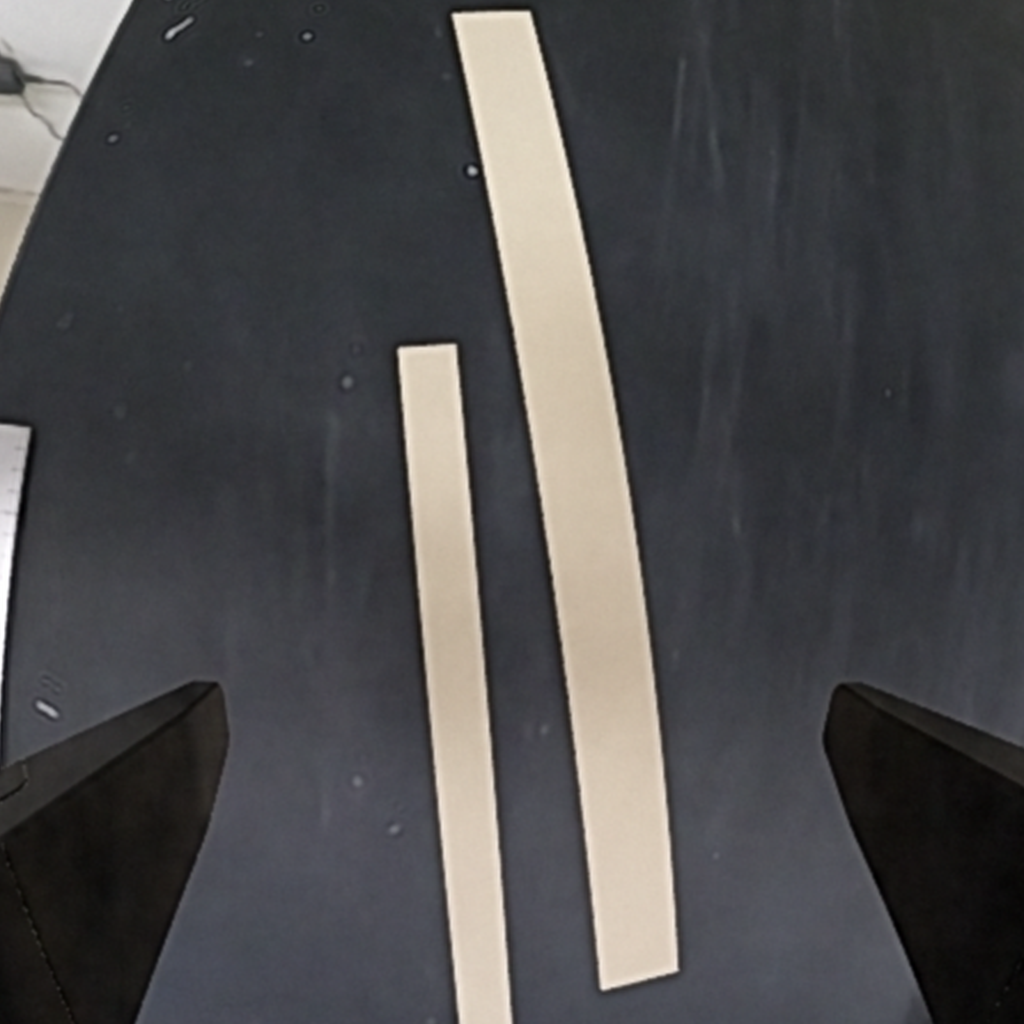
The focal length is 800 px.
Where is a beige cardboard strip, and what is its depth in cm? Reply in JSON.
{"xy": [616, 768], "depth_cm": 23.0}
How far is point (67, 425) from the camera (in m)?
0.213
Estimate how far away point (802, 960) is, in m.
0.241
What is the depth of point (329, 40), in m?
0.216
